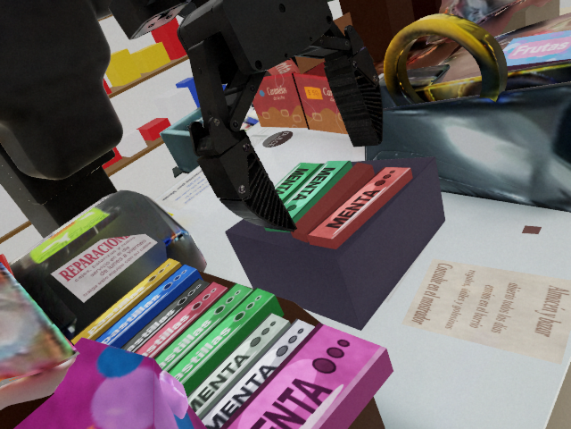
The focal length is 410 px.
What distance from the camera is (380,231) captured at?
296mm

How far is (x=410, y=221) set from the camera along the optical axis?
0.32 m

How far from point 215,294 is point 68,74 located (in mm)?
585

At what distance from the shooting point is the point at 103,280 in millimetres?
295

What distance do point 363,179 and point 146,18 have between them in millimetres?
199

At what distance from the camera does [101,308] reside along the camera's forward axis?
0.945ft

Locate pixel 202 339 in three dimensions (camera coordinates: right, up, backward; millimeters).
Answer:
(-45, -67, -222)

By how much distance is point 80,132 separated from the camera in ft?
2.35

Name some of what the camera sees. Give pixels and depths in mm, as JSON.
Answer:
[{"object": "red candy box", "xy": [284, 108], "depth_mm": 603}, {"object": "red mint pack", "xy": [353, 212], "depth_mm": 289}]

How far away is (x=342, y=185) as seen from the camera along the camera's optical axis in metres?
0.32

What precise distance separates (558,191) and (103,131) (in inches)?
27.66

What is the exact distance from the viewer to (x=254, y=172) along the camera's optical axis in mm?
256

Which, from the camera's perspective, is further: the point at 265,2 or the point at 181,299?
the point at 181,299

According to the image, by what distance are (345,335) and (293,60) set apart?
43.0 centimetres

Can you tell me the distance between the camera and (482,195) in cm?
36.8

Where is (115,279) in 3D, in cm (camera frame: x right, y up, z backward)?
(-12.2, -4.6, -29.8)

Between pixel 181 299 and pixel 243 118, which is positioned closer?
pixel 243 118
